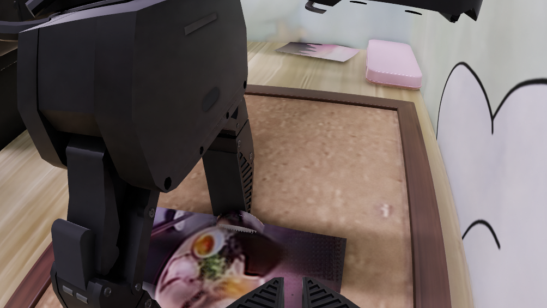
end effector lateral offset to the pink pencil case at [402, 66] - 7 inches to the right
vertical error from the gripper's centerline to the pink pencil case, wrist view - 7 inches up
remaining TCP advance to the pink pencil case - 14 inches
